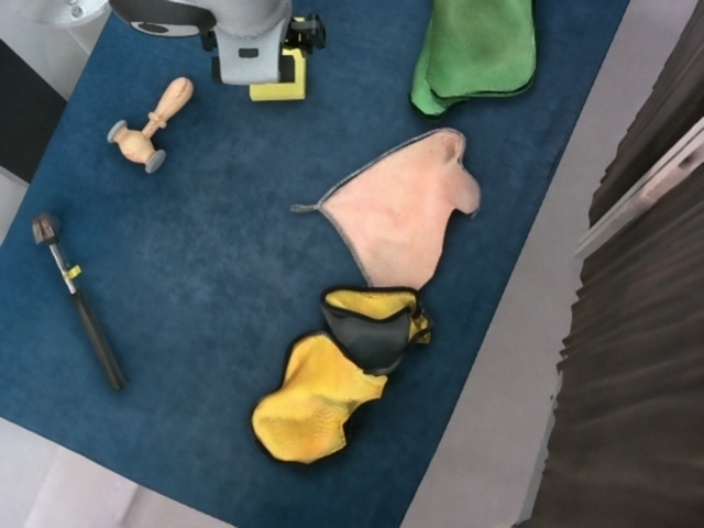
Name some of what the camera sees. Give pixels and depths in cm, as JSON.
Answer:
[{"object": "green cloth", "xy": [487, 33], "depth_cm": 164.2}, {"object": "wooden mallet", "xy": [145, 153], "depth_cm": 163.3}, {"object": "pink cloth", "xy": [411, 189], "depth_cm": 161.4}]

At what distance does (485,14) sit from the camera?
1637 mm

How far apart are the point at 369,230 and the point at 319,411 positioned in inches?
9.07

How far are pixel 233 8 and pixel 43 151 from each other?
0.827 meters

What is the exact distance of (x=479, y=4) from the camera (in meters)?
1.638

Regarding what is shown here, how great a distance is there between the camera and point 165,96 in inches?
64.71

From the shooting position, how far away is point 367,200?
5.357 feet

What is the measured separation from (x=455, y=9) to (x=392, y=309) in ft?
1.243

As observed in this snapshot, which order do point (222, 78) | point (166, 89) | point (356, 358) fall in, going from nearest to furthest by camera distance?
point (222, 78), point (356, 358), point (166, 89)

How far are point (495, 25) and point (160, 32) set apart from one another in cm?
46.1

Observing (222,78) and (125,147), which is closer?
(222,78)

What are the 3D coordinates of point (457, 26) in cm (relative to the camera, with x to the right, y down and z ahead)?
(13.0, -29.3, 163.8)

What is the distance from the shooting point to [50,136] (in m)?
2.061

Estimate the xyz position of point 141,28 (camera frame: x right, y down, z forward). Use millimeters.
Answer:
(-218, -244, 1370)

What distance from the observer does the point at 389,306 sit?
1616 millimetres

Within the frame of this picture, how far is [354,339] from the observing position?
1.562 metres

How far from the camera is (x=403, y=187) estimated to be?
1.619 m

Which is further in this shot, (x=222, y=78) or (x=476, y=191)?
(x=476, y=191)
